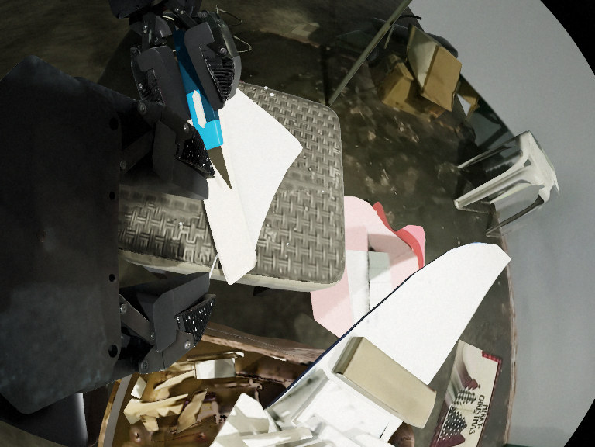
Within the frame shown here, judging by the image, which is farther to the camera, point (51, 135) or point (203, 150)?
point (203, 150)

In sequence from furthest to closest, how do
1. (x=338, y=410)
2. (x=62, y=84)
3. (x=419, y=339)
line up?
(x=419, y=339), (x=338, y=410), (x=62, y=84)

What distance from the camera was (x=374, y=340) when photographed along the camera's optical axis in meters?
0.327

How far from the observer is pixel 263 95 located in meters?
0.398

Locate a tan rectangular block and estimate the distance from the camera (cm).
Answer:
(415, 398), 28.3 cm

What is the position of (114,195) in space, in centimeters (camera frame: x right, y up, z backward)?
(-5.5, 0.8, -6.8)

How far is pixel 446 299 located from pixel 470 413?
1060 millimetres

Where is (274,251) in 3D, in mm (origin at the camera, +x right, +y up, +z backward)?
(-28, -34, -327)

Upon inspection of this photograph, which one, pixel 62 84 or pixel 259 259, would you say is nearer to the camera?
pixel 62 84

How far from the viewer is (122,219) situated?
0.273 metres

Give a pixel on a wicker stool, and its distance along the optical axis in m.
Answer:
(297, 249), 0.338 m

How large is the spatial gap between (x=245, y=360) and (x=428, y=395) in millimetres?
261

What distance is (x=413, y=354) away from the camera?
0.340 meters

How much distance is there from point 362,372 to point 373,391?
0.102 ft

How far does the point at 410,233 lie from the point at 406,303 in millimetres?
649

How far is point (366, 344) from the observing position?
289 mm

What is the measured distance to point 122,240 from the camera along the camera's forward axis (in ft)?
0.875

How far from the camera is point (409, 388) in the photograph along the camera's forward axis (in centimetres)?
28.6

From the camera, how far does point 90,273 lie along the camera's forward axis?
0.057 m
